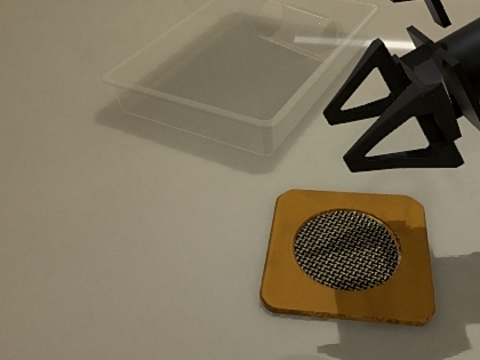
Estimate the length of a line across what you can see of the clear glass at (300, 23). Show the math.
Real span ≈ 6.2 cm
Edges: (292, 50), (306, 8)
Apparent span = √((306 - 292)² + (50 - 8)²) = 44 px
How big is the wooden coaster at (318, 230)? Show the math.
Real span ≈ 14.5 cm
Edges: (267, 247), (430, 262)
Apparent span = √((430 - 267)² + (262 - 247)²) = 164 px
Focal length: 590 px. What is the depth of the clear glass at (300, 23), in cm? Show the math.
Distance from the camera = focal length × real span / apparent span = 590 × 6.2 / 44 = 83.1 cm
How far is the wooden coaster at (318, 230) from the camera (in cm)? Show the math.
Distance from the camera = focal length × real span / apparent span = 590 × 14.5 / 164 = 52.2 cm
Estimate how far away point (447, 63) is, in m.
0.406
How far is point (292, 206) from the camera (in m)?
0.584
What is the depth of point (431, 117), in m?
0.405
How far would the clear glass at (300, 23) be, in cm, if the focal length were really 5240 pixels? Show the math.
Distance from the camera = focal length × real span / apparent span = 5240 × 6.2 / 44 = 738.4 cm
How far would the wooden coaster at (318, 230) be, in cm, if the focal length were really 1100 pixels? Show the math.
Distance from the camera = focal length × real span / apparent span = 1100 × 14.5 / 164 = 97.3 cm
